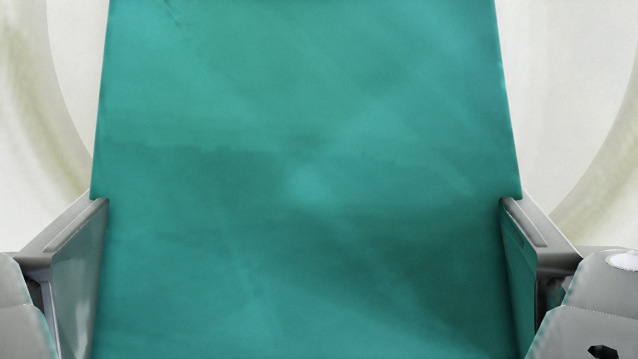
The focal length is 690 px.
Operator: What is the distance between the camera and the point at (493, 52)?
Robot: About 12cm
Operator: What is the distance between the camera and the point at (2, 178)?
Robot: About 17cm
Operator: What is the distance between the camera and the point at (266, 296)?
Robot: About 11cm
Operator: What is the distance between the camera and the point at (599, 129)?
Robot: About 18cm
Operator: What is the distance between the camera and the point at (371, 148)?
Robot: About 12cm
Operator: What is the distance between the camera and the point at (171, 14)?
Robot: About 13cm
